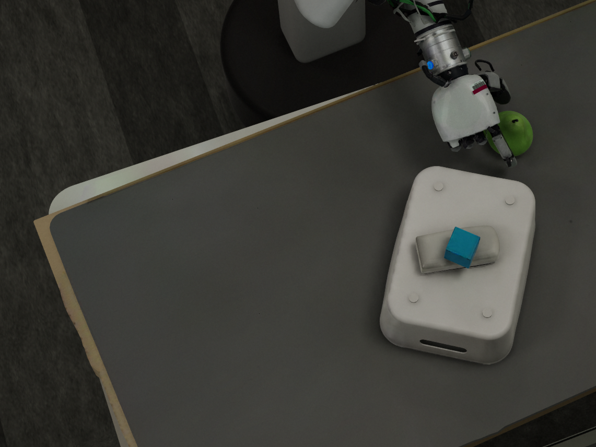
checking depth order, point (104, 129) or the white plastic bin at pixel (481, 314) nearer the camera? Return JSON.

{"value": "white plastic bin at pixel (481, 314)"}

What is the Euclidean distance between point (442, 384) and point (117, 75) in feet? Return JSON.

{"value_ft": 4.7}

From where this photo was taken, how far away is point (316, 390) in feet? Return JSON.

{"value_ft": 7.1}

Based on this photo, what's the distance between the white plastic bin at pixel (481, 314) and the blue cube at pixel (456, 247) in feet? Return JSON.

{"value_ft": 0.4}

